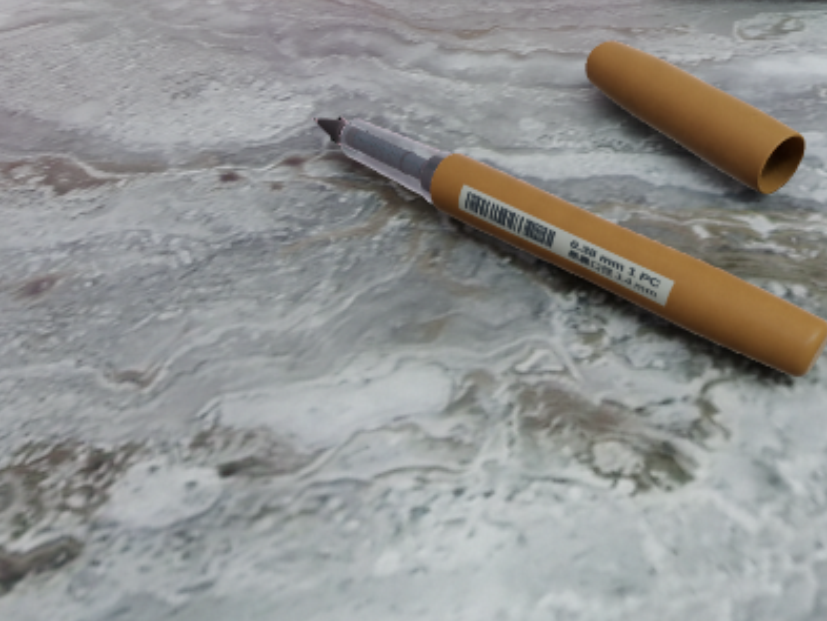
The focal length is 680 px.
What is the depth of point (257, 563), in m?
0.10
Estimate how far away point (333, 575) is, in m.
0.09
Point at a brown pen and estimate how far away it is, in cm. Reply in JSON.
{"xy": [802, 339], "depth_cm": 10.3}
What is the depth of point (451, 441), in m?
0.11
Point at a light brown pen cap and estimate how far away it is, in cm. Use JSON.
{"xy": [756, 152], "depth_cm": 13.5}
